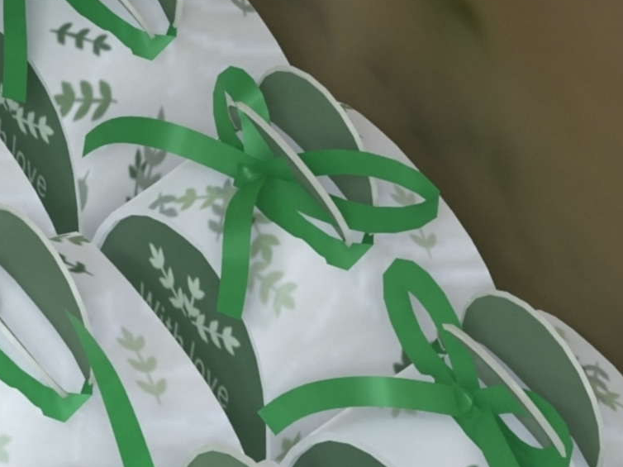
delta depth the spot at column 184, row 4 vs the spot at column 113, row 426?

About 10.6 cm.

Can you tell how far the spot at column 85, row 25 is from the camera?

About 58.4 cm.

Camera distance of the spot at column 384, row 454?

About 51.7 cm.

What's the as-the-crow-flies distance from the spot at column 384, row 454 to the spot at column 287, row 331?

About 4.1 cm.

how about the spot at column 364, row 170, is it farther than 100 cm from the camera

No.

how far away is the spot at column 150, row 420 from the camera in this shot

About 52.9 cm.

